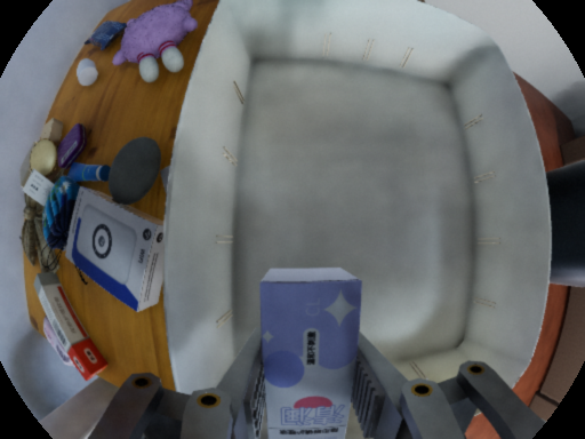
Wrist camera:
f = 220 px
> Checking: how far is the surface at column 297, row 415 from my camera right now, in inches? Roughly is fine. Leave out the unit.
3
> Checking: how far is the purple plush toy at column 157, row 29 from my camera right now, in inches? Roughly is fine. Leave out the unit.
6
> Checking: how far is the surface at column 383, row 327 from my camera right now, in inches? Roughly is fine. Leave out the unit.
6
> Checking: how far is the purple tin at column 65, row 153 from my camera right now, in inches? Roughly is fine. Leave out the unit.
7
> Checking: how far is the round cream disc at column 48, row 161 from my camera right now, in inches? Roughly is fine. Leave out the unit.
6
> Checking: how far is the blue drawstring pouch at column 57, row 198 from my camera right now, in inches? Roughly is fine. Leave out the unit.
6
